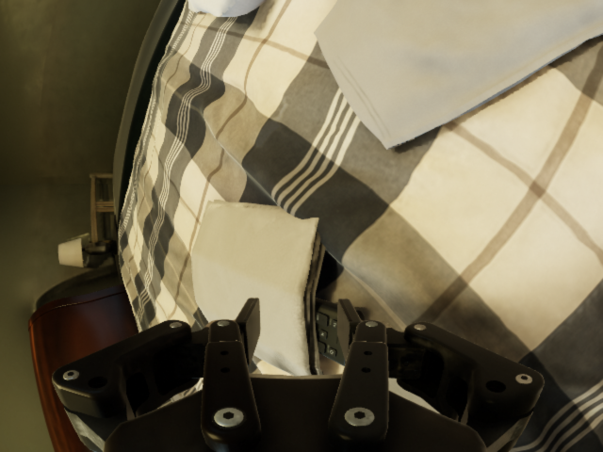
Relative to the camera, is the spot at (429,59) farther off than the spot at (464,376)? -> Yes
Relative to the camera, is the spot at (333,346) farther off than the spot at (165,8)? -> No
Relative to the camera, is the spot at (274,350) farther off than the spot at (85,332)? -> No
Can you tell if the spot at (279,40) is more than 53cm away from the camera? -> No
